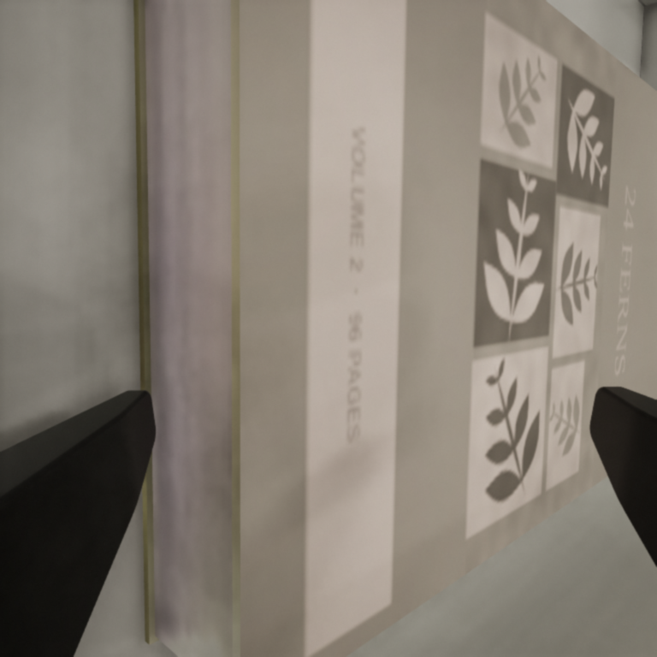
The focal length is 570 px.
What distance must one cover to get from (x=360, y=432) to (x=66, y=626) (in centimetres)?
6.8

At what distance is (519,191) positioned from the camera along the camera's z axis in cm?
17.4

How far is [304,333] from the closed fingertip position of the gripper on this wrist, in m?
0.02

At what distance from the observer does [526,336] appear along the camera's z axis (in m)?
0.18

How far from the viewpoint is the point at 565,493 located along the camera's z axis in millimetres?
218

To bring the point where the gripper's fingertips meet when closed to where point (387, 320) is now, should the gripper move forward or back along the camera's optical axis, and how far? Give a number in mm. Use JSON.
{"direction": "forward", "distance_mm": 21}

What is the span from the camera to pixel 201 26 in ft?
0.35

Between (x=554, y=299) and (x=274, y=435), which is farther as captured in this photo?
(x=554, y=299)

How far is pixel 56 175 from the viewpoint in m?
0.11

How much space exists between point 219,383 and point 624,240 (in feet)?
0.67

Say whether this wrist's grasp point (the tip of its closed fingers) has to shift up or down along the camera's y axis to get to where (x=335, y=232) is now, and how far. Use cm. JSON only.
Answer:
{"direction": "up", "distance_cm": 3.7}

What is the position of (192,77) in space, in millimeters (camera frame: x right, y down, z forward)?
(-26, -49, 111)

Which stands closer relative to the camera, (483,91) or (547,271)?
(483,91)

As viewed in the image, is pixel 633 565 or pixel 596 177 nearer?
pixel 596 177

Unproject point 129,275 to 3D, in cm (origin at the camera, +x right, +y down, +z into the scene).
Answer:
(-4.4, -1.2, 12.6)

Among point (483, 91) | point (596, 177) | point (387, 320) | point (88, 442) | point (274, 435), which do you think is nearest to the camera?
point (88, 442)

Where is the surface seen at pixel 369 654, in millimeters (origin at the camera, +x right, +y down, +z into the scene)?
(13, 106, 186)

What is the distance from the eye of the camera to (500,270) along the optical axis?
0.17m

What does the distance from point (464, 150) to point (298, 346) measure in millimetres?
75

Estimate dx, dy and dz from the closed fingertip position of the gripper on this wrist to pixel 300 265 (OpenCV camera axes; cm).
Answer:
(-1.4, -2.9, 0.0)

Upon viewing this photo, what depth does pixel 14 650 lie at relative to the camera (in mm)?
69

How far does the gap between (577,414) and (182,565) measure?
6.33 inches

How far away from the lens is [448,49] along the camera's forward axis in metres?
0.14

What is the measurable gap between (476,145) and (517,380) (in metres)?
0.07

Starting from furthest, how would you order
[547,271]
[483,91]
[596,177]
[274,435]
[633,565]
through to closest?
1. [633,565]
2. [596,177]
3. [547,271]
4. [483,91]
5. [274,435]

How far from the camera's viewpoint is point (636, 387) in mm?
271

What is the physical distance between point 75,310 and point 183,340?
23mm
